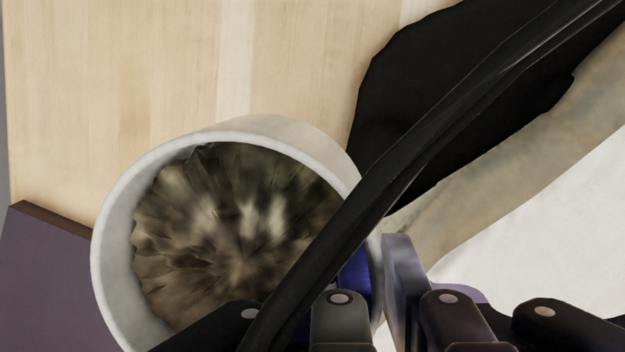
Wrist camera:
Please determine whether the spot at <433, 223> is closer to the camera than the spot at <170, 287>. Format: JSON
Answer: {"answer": false}
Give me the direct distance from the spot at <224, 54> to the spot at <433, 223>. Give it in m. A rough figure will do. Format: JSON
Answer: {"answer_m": 0.21}
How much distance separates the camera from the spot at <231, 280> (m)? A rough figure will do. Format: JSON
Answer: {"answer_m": 0.17}
